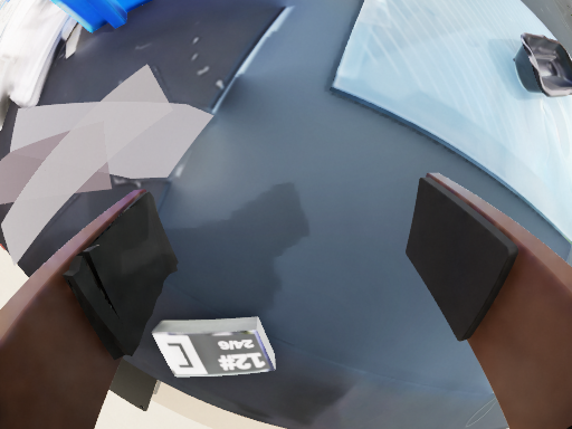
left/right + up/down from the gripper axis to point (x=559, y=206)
It's 240 millimeters right and 15 millimeters down in the gripper's frame.
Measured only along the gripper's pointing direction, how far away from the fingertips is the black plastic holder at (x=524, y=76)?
About 74 millimeters along the axis.
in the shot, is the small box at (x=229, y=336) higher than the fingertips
No.
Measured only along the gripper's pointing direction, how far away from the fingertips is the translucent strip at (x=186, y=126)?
About 63 millimeters along the axis.
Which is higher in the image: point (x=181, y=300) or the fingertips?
The fingertips are higher in the image.
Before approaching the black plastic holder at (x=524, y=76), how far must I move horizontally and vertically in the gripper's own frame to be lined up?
It's 175 millimeters right and 77 millimeters up.
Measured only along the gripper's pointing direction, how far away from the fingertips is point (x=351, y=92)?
About 67 millimeters along the axis.
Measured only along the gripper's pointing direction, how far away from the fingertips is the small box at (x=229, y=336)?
About 11 millimeters along the axis.
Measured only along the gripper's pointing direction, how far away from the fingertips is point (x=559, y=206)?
About 49 millimeters along the axis.
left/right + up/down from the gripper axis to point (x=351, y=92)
Shift 33 millimeters right and 37 millimeters up.
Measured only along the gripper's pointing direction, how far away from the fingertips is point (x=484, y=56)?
About 87 millimeters along the axis.
